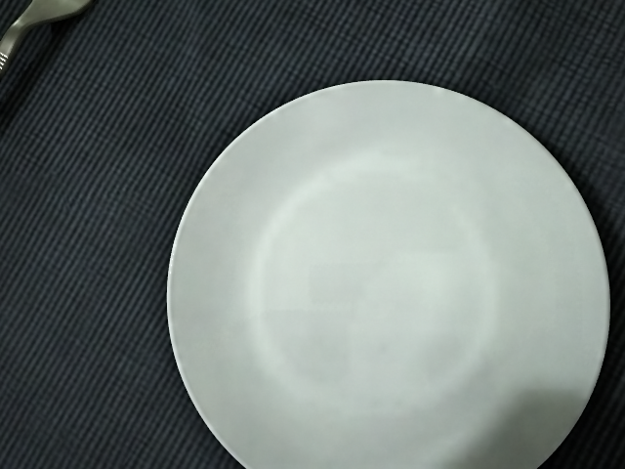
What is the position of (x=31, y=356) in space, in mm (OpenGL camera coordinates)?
(-105, -45, -162)

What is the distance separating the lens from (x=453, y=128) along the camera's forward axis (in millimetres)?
143

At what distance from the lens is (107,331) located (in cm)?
16.0

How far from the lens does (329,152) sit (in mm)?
149

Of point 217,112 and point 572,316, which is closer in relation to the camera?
point 572,316

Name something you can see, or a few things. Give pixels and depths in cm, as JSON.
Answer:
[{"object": "white plate", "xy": [450, 279], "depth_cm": 14.1}]

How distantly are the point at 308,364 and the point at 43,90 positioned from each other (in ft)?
0.486

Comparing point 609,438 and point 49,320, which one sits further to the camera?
point 49,320

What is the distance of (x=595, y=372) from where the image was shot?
129 mm

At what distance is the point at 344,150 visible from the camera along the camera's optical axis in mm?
148

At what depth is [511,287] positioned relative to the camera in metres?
0.139

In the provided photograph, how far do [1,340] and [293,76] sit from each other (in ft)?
0.485

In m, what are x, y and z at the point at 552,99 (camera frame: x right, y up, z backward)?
(0.083, 0.047, -0.151)

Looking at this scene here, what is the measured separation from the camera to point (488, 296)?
0.140m

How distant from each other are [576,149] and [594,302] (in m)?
0.052

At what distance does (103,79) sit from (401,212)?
0.126 m

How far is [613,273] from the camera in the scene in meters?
0.143
